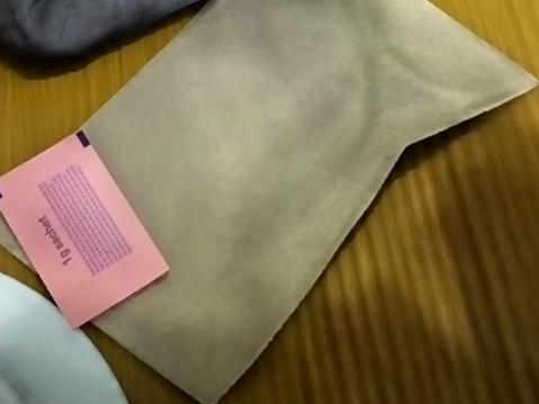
Width of the pink packet at (104, 257) please. (Unit: centimeters) Reply in plain English.
Answer: roughly 3.5 cm
Tell me how far it is between the brown napkin at (315, 37) and the pink packet at (104, 257). (Unit: centimeters) Reply in plain English.
Answer: 10.4 cm or so.
